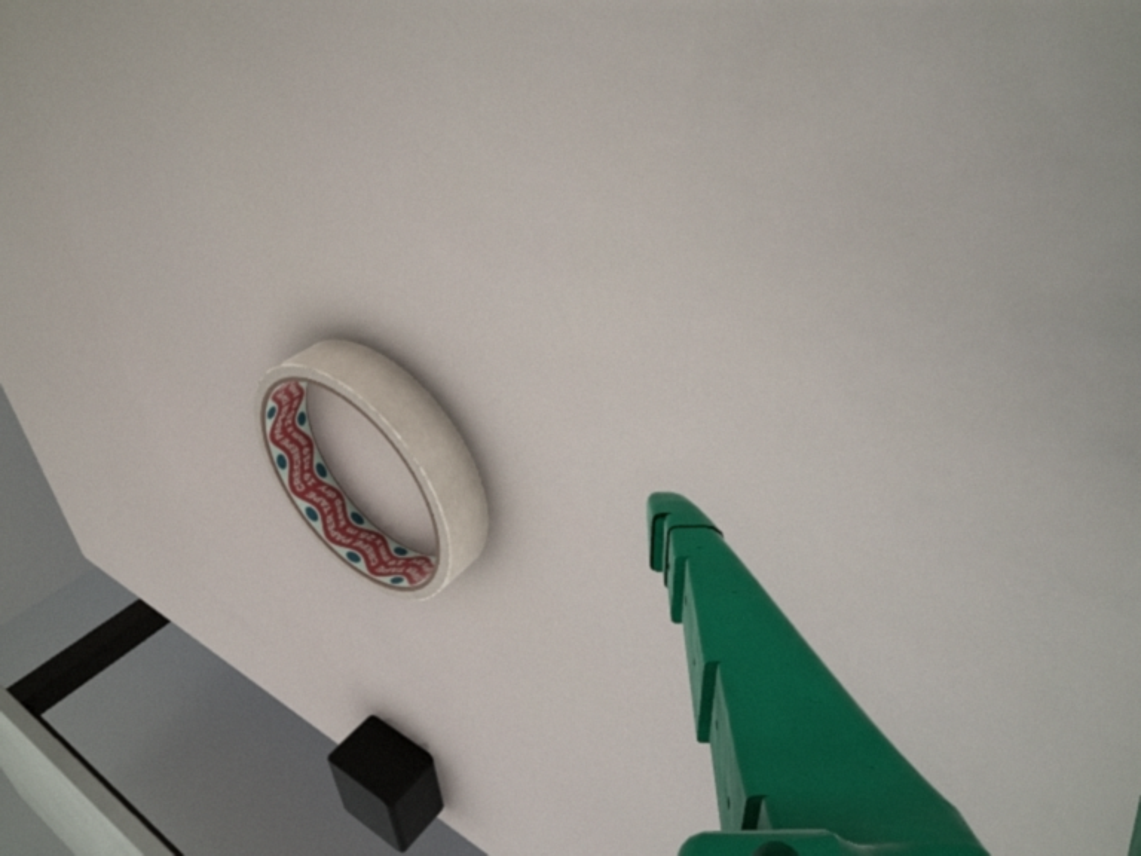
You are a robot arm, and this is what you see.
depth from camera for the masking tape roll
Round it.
about 26 cm
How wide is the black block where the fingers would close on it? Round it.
about 6 cm
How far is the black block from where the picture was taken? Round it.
about 39 cm
